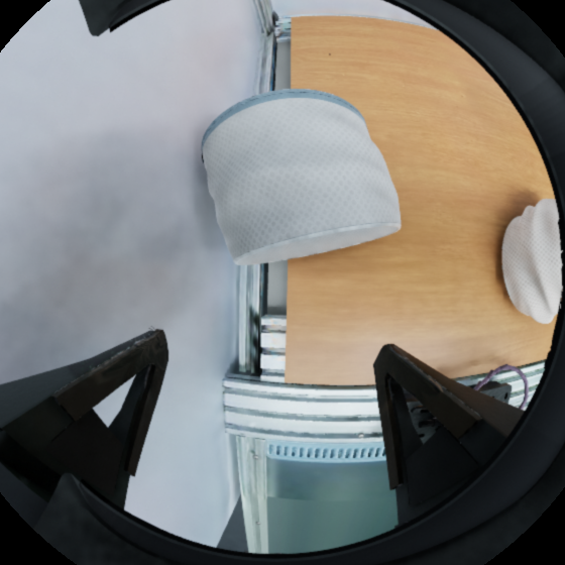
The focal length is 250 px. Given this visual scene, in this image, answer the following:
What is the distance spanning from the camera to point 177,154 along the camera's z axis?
180mm

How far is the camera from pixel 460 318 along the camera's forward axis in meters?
0.27

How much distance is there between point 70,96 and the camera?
65 millimetres

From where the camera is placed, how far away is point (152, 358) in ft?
0.27

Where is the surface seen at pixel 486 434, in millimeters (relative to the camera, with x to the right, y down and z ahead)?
(47, 36, 35)

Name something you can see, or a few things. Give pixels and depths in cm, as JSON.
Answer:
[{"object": "white laundry bag", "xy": [333, 199], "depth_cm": 14.1}]

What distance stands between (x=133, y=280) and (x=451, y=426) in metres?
0.18

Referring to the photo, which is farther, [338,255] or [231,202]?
[338,255]

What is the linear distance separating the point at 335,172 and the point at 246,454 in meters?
0.38

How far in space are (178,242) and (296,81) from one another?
0.33 meters

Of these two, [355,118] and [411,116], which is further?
[411,116]

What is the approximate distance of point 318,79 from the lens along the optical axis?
0.972 ft

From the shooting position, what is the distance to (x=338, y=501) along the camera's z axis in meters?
0.29

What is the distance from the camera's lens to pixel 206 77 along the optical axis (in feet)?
0.64

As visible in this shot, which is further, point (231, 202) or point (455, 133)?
point (455, 133)

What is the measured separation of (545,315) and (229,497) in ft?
1.89

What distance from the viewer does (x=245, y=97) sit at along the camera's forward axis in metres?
0.33

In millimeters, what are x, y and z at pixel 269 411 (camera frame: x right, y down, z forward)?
(-17, 174, 300)
